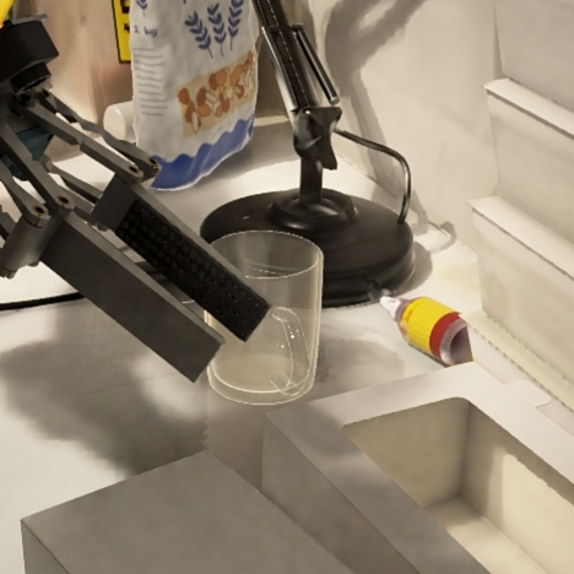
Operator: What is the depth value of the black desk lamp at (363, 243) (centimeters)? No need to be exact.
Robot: 100
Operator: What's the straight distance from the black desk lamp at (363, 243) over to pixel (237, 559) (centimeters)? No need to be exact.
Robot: 51
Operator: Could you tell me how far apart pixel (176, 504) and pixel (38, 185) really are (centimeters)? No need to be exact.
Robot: 13
